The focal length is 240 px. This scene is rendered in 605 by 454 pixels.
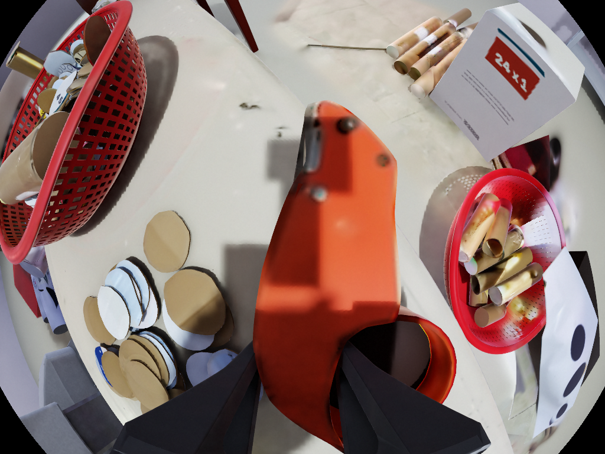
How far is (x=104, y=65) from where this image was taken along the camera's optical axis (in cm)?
8.6

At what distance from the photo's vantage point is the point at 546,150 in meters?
0.506

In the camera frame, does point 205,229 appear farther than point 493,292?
No

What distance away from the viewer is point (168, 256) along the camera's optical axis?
0.555 feet

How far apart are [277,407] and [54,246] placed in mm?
360

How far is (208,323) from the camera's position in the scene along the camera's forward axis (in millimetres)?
155

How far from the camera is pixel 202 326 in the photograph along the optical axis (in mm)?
156

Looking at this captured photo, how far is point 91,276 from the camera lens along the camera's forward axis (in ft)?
0.600

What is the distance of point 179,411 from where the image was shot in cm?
3.9

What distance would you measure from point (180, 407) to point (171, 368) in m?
0.154

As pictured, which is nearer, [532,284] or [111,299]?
[111,299]

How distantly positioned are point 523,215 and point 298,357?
0.759 m

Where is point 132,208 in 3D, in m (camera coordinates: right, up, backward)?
(-0.161, 0.017, -0.181)

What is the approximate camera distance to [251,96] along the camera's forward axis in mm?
177

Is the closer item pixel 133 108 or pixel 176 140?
pixel 133 108

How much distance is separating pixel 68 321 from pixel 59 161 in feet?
0.843

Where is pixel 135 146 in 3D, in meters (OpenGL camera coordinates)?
(-0.170, 0.082, -0.188)
